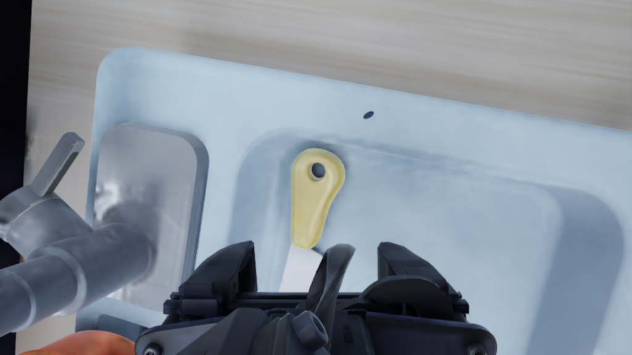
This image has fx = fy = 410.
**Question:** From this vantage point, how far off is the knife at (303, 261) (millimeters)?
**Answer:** The knife at (303, 261) sits about 242 mm away.

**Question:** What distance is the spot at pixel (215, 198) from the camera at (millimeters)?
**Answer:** Maybe 192 mm.

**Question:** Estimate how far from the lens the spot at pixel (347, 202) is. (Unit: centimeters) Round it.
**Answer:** 24 cm.

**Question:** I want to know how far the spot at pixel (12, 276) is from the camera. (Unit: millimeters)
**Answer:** Depth: 135 mm.

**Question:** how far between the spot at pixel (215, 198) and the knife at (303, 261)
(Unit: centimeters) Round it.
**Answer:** Around 8 cm.

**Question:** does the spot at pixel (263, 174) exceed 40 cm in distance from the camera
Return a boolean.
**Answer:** False

